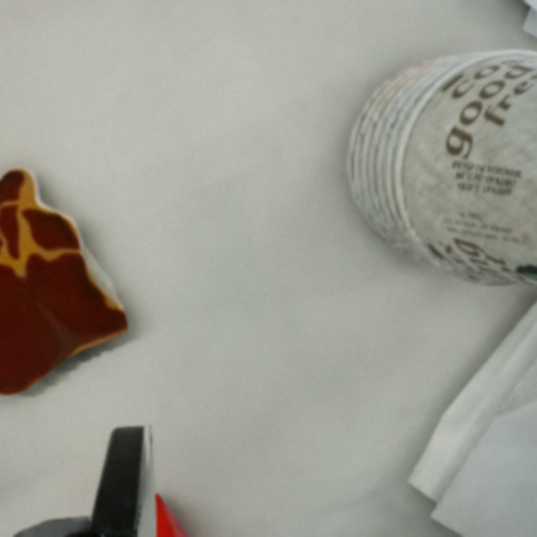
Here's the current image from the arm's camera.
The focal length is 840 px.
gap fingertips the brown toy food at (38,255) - 21 cm
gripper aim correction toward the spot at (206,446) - left: 3 cm / down: 10 cm
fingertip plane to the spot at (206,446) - 20 cm
